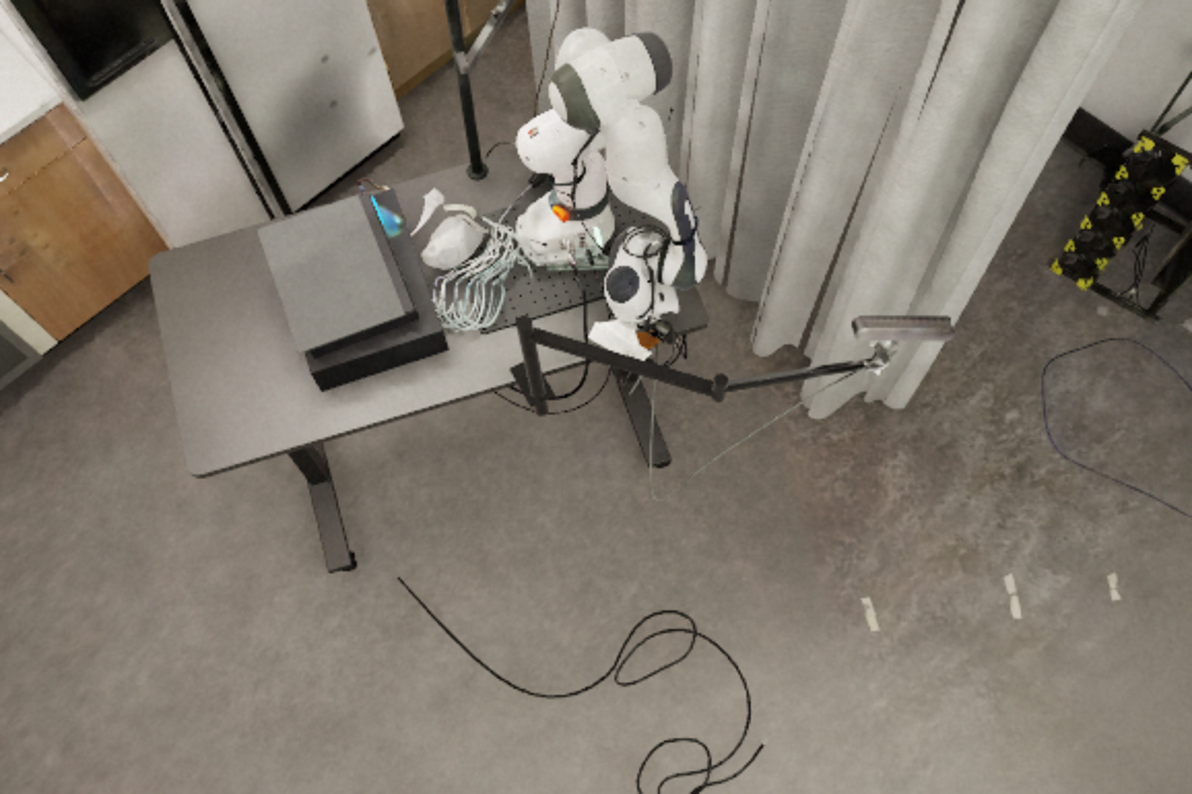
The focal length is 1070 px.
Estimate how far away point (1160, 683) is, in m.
2.847
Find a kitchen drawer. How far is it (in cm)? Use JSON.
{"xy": [7, 176], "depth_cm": 278.7}
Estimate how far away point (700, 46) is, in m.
2.540
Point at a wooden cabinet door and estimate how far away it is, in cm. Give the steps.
Pixel: (87, 227)
Endpoints: (3, 288), (129, 196)
Size in pixels = sqrt((129 - 3)**2 + (288 - 196)**2) = 156 px
Physical size ~ 44.3 cm
Distance from the camera = focal length * physical size / size in pixels = 1070 * 44.3 / 156 = 303.9 cm
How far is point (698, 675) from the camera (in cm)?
294.9
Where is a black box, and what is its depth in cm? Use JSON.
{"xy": [415, 347], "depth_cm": 235.3}
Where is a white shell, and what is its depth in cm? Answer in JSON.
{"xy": [448, 234], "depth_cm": 241.0}
